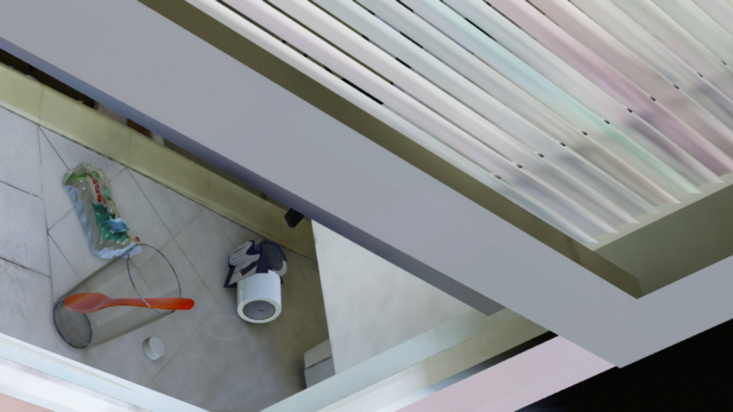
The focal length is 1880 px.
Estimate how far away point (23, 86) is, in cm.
227.9
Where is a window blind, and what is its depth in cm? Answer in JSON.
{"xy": [495, 87], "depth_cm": 142.9}
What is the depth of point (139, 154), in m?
2.422
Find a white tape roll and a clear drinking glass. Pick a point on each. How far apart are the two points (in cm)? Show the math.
White tape roll: pixel (255, 287), depth ≈ 243.1 cm
Clear drinking glass: pixel (90, 309), depth ≈ 210.3 cm
Offset in the image plane ≈ 16.5 cm
Depth offset = 243.1 - 210.3 = 32.8 cm
Total distance = √(offset in the image plane² + depth offset²) = √(16.5² + 32.8²) = 36.7 cm
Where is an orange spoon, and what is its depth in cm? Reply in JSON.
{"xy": [159, 304], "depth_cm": 211.0}
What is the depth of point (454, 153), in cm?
149.1
